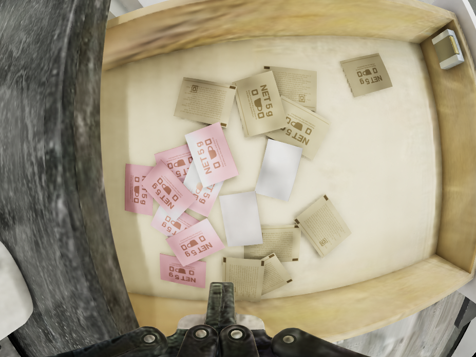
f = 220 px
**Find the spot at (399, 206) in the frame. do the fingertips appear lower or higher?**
The fingertips are lower in the frame.

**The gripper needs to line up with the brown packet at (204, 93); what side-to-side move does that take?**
0.9 inches to the left, approximately.

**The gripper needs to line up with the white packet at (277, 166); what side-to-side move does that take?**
2.1 inches to the right, approximately.

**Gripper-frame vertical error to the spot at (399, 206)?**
The gripper's vertical error to the spot at (399, 206), expressed in its own frame, is 0.6 inches up.

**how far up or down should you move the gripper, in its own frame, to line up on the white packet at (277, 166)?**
You'd move 2.6 inches up.

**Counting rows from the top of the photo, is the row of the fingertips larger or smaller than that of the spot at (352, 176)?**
The row number is larger for the fingertips.

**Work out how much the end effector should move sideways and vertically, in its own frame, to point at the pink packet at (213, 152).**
Shift 0.5 inches to the left and 3.2 inches up.

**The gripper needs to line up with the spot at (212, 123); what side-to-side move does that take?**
0.5 inches to the left, approximately.

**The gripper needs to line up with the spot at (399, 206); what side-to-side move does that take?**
8.4 inches to the right, approximately.

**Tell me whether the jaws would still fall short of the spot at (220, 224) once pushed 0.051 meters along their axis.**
Yes

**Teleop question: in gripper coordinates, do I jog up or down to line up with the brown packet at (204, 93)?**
Shift up.

